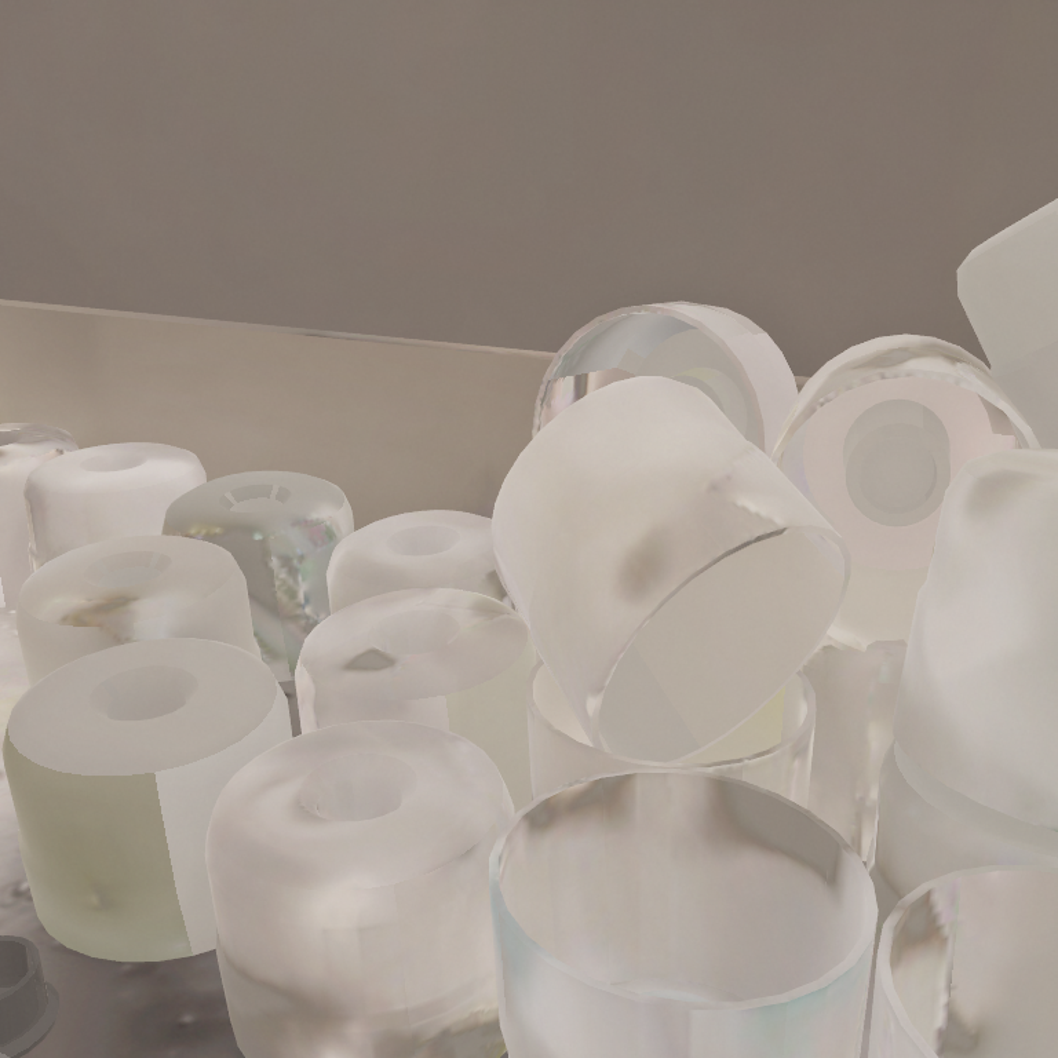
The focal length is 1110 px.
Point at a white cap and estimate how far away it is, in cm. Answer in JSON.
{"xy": [598, 529], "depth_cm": 20.7}
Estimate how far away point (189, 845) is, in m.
0.222
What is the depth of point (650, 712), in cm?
24.4
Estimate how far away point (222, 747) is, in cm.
22.3
